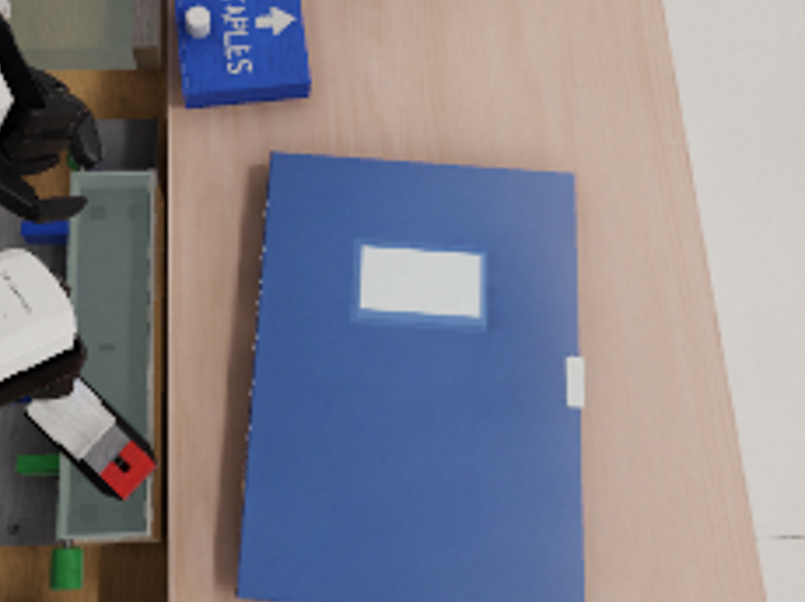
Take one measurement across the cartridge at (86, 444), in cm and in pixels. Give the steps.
Physical size ≈ 4.7 cm
Opposite edges: (70, 461), (118, 413)
Size in the image = √((118 − 70)² + (461 − 413)²) = 68 px
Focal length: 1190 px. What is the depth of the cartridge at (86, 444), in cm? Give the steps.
Depth = focal length × physical size / size in the image = 1190 × 4.7 / 68 = 82.2 cm
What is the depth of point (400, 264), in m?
0.87
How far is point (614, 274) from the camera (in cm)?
91.1
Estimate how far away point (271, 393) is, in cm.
83.4
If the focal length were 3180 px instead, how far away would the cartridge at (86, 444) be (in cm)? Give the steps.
Depth = focal length × physical size / size in the image = 3180 × 4.7 / 68 = 219.8 cm
